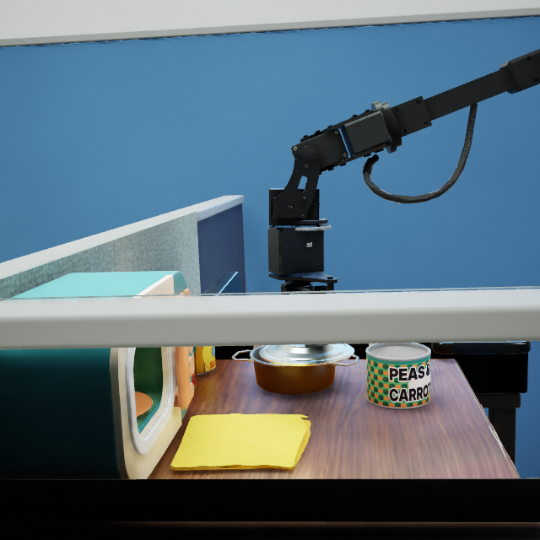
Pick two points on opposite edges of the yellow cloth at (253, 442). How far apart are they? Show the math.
Actual span: about 11.1 cm
Endpoints: (180, 442), (307, 442)
Apparent span = 307 - 180 = 127 px
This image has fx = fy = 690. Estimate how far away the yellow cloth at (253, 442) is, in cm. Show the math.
Distance from the camera = focal length * actual span / apparent span = 690 * 11.1 / 127 = 60.3 cm
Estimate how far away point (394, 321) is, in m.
0.392
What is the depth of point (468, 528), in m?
0.466
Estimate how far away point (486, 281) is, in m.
1.851
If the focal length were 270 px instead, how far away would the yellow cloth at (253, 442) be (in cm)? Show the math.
Distance from the camera = focal length * actual span / apparent span = 270 * 11.1 / 127 = 23.6 cm
